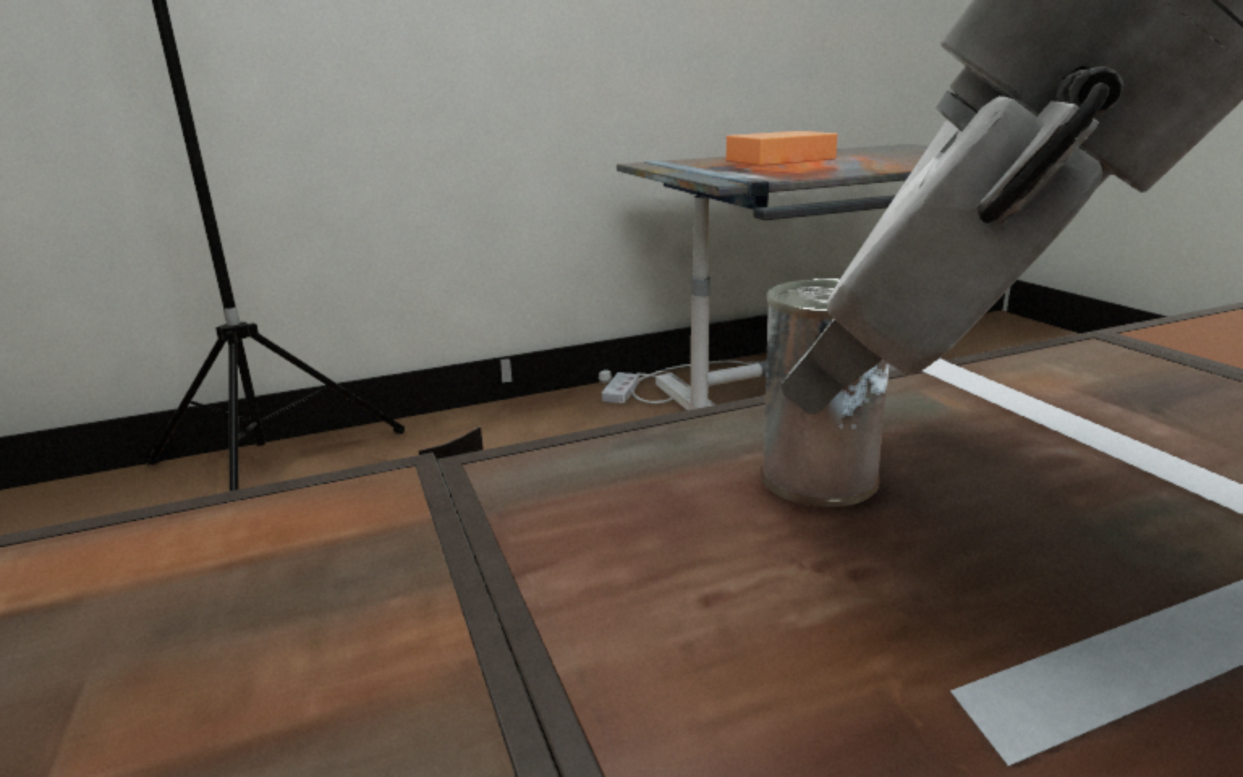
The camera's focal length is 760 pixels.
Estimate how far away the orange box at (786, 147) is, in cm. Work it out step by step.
Physical size ≈ 30.3 cm
Edge pixels: (727, 151), (836, 144)
Size in the image = √((836 - 727)² + (151 - 144)²) = 109 px
Depth = focal length · physical size / size in the image = 760 · 30.3 / 109 = 211.3 cm
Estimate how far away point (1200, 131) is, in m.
0.24
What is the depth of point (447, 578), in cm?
29.3
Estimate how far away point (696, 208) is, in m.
2.02
